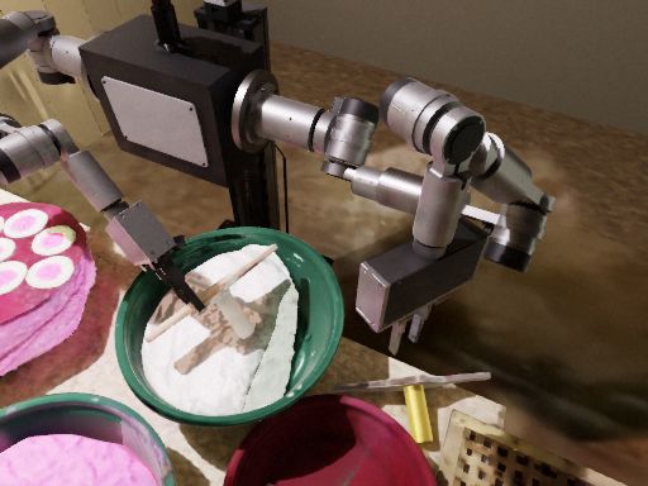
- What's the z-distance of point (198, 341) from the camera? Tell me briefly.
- Looks like 69.7 cm.
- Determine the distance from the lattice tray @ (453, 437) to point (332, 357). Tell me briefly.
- About 26.2 cm.
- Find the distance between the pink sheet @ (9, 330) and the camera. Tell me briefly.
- Roughly 72.0 cm from the viewpoint.
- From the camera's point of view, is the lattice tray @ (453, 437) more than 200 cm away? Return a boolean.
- False
